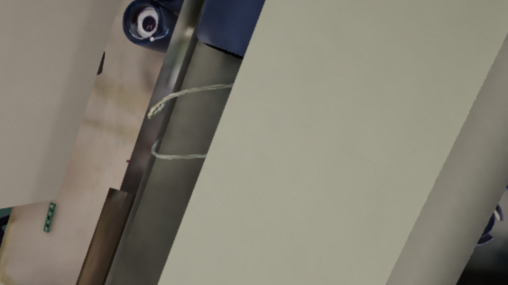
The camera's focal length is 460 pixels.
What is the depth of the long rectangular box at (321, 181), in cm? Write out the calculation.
Real size: about 15.4 cm
Edges: (212, 140), (417, 218)
Size in pixels = sqrt((417 - 212)^2 + (218 - 140)^2) = 219 px
Depth = focal length * real size / size in pixels = 460 * 15.4 / 219 = 32.3 cm
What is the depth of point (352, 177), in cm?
31.8
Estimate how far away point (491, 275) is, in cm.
79.6
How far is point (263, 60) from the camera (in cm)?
33.4
